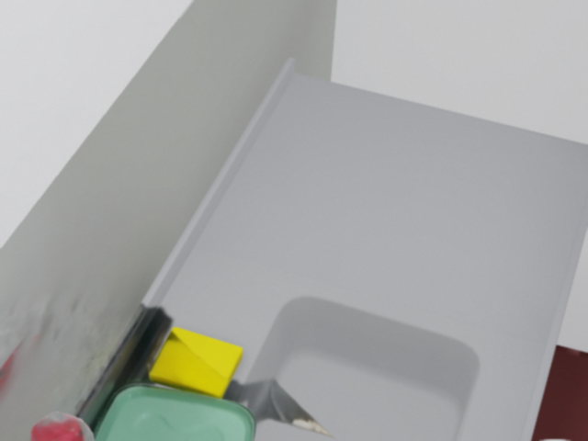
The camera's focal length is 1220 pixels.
the point at (238, 325) distance to camera (m) = 1.8
the yellow sponge near (186, 366) distance from lens (m) = 1.7
real distance the yellow sponge near (186, 366) to the point at (338, 303) (m) = 0.3
range to the point at (504, 435) (m) = 1.7
3D distance between the point at (419, 339) and the point at (504, 435) (m) = 0.2
depth at the point at (211, 419) (m) = 1.7
